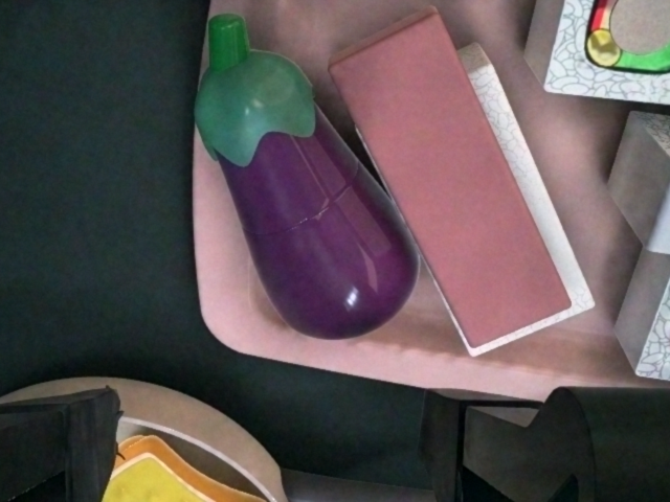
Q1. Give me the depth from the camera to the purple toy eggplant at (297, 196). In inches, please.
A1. 8.2 inches

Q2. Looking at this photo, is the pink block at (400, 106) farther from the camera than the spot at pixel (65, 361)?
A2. no

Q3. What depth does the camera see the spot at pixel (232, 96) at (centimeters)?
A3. 19.9 centimeters

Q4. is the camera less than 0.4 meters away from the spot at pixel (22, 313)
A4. yes

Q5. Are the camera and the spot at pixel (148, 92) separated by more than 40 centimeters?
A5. no

